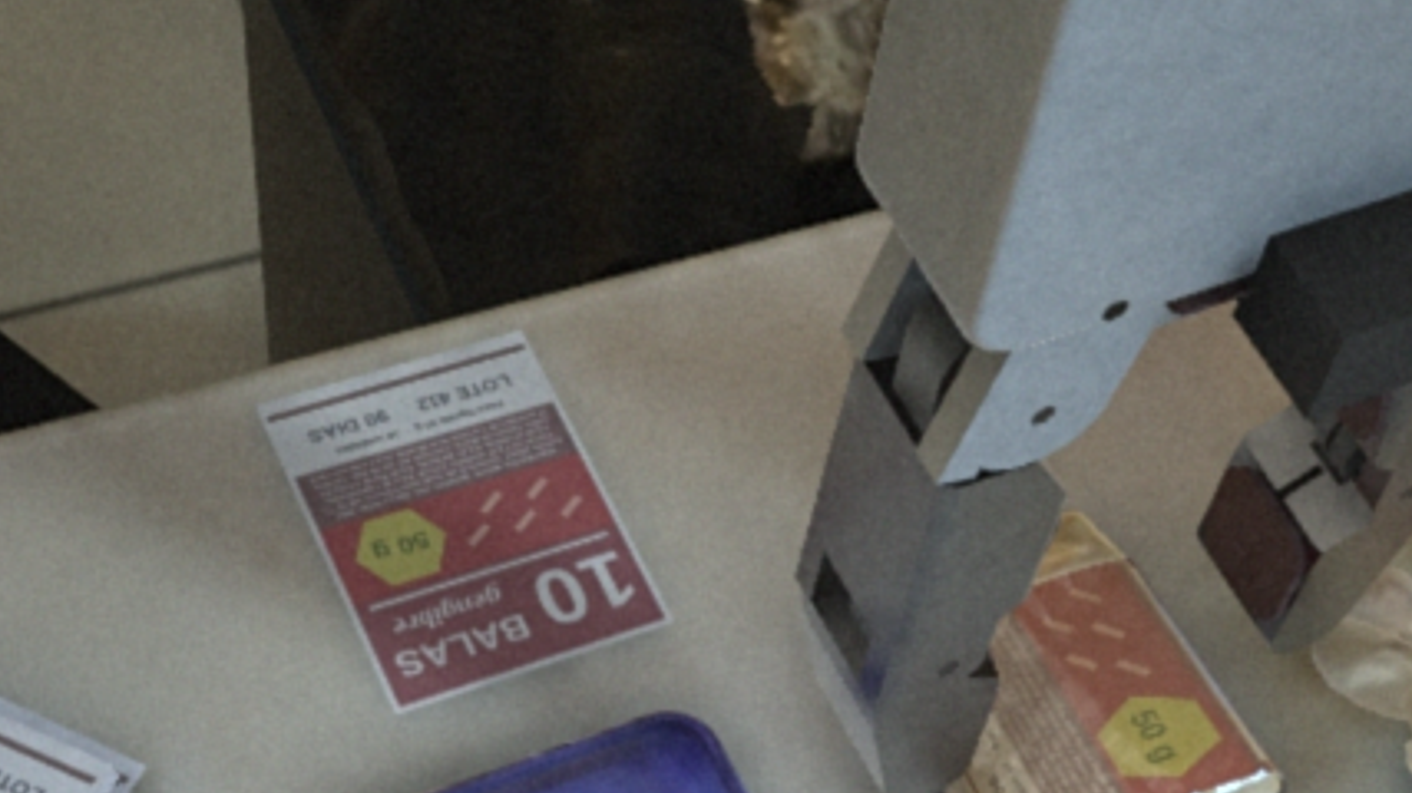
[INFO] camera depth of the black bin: 1289 mm.
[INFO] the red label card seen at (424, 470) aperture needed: 67 mm.
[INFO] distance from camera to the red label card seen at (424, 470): 638 mm.
